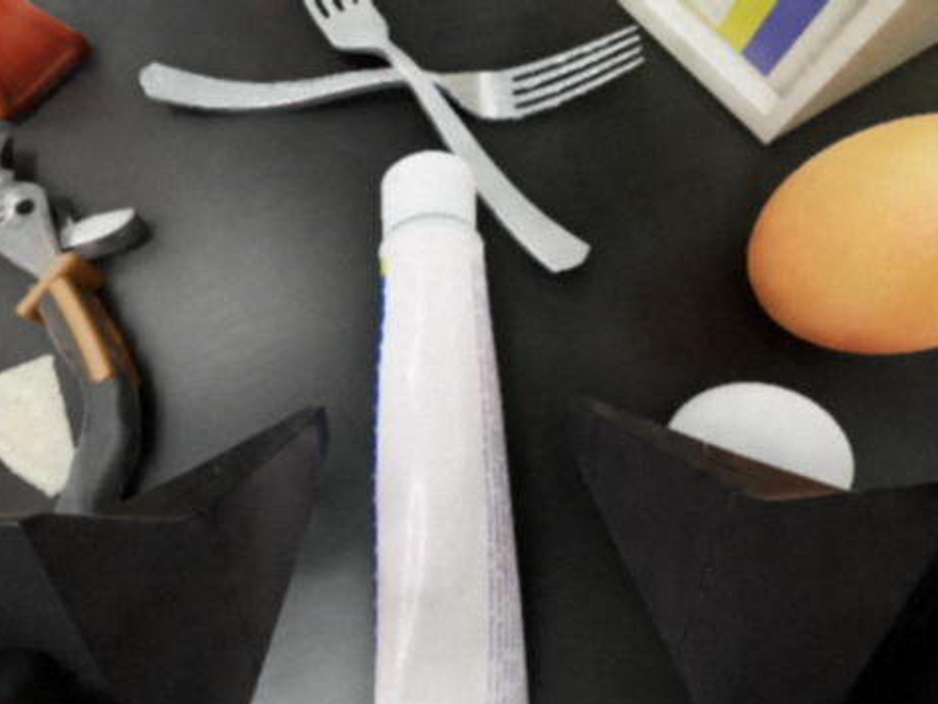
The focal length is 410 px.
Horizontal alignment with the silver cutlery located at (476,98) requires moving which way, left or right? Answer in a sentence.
Aligning the TCP with the silver cutlery located at (476,98) requires a shift to the right.
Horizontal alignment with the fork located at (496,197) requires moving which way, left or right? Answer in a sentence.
Aligning the TCP with the fork located at (496,197) requires a shift to the right.
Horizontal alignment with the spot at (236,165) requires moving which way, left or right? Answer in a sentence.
Aligning the TCP with the spot at (236,165) requires a shift to the left.
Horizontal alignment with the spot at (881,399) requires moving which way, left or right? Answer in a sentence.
Aligning the TCP with the spot at (881,399) requires a shift to the right.
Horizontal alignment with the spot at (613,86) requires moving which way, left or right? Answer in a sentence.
Aligning the TCP with the spot at (613,86) requires a shift to the right.
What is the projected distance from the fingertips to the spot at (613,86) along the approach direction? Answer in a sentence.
Depth-wise, along the approach, the spot at (613,86) lies in front of the fingers by 4.3 in.
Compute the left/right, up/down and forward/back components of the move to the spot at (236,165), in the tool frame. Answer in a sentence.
Using the gripper's own axes, the move from the fingertips to the spot at (236,165) is 3.1 in to the left, 2.6 in up and 3.5 in forward.
